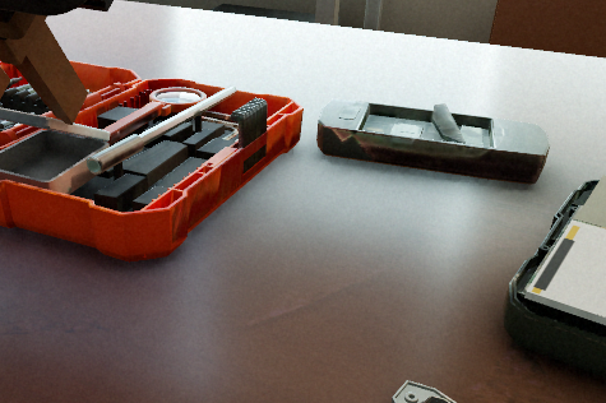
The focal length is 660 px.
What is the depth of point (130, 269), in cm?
22.6
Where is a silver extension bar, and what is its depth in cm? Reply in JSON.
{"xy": [106, 158], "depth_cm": 24.2}
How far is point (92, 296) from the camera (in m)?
0.212
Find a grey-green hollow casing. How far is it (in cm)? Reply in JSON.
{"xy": [362, 138], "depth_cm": 30.6}
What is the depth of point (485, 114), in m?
0.386
